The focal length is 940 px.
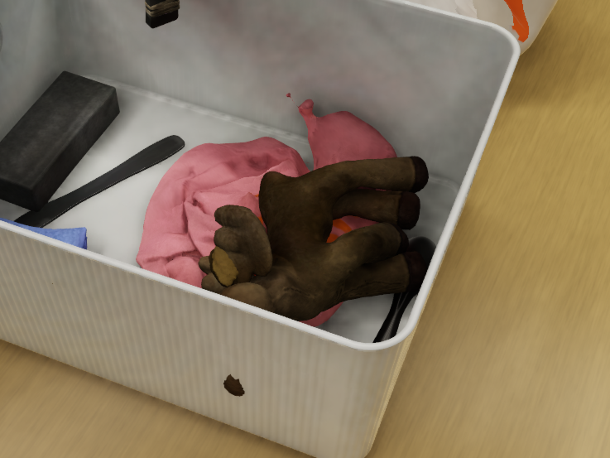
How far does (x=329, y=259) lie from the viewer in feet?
2.036

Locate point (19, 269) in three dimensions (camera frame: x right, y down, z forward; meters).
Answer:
(-0.171, 0.024, 0.563)

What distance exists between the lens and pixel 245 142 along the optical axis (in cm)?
77.1

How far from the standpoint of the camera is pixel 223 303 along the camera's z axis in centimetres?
49.6

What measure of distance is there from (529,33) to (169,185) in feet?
1.130

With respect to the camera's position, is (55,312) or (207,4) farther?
(207,4)

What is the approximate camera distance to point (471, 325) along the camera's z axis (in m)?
0.682

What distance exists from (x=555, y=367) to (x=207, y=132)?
0.342 meters

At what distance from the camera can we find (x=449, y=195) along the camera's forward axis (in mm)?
759

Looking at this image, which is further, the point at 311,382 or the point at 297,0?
the point at 297,0

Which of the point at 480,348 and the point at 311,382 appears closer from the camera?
the point at 311,382

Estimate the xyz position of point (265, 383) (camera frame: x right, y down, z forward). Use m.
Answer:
(-0.023, 0.091, 0.554)

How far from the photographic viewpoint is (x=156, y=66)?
799mm

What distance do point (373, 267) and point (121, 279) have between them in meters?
0.210

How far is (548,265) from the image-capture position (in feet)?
2.363

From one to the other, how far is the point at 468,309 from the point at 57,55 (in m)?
0.402

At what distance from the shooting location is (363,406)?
538 mm
